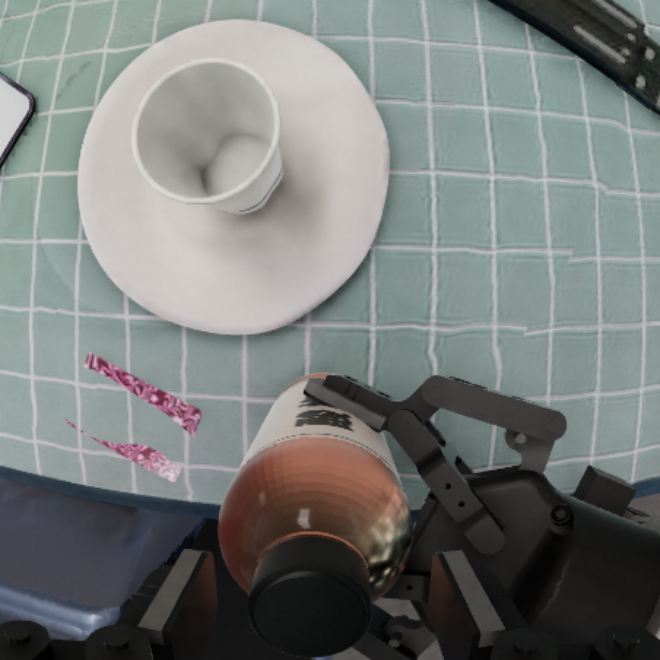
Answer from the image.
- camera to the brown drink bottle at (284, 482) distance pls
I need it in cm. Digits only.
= 13.3
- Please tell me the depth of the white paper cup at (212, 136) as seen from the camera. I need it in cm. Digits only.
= 25.9
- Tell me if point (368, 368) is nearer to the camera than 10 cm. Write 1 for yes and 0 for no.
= 0
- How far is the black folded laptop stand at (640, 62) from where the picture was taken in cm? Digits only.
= 26.3
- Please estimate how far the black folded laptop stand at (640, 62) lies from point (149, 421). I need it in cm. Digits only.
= 42.7
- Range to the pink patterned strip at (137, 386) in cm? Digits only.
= 29.1
